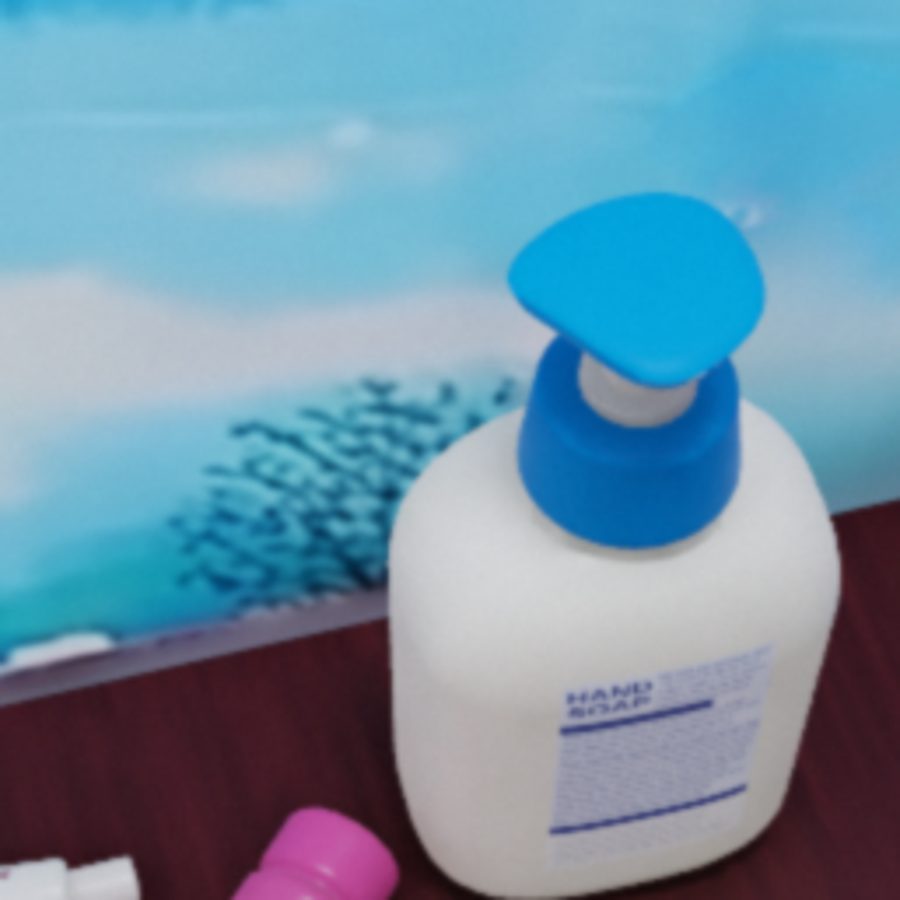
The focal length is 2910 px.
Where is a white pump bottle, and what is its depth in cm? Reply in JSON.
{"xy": [548, 740], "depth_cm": 59.4}
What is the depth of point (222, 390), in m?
0.65
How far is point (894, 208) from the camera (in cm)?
65.9
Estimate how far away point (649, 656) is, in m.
0.58
